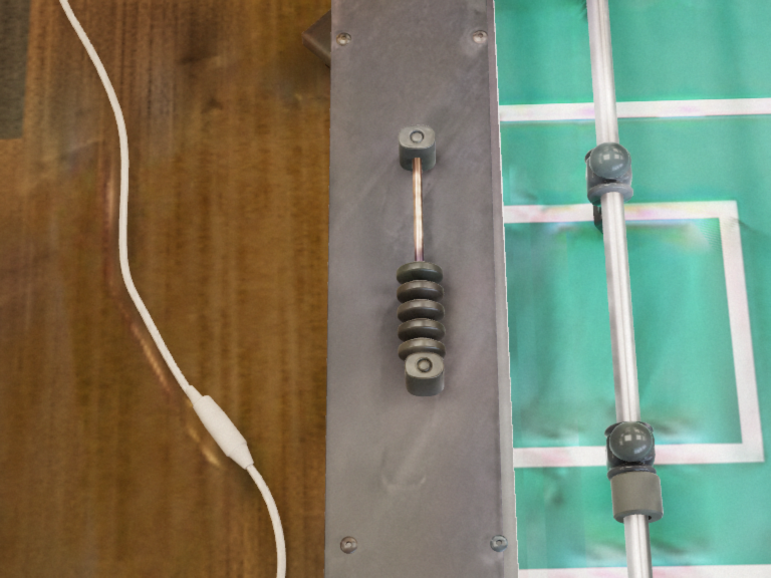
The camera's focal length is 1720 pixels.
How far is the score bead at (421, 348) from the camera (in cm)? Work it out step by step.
Actual size ≈ 3.0 cm
Edge pixels: (397, 350), (444, 347)
Size in pixels = √((444 - 397)² + (350 - 347)²) = 47 px
Depth = focal length · actual size / size in pixels = 1720 · 3.0 / 47 = 109.8 cm
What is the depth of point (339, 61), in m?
1.22
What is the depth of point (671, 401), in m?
1.22
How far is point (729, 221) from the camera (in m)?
1.28
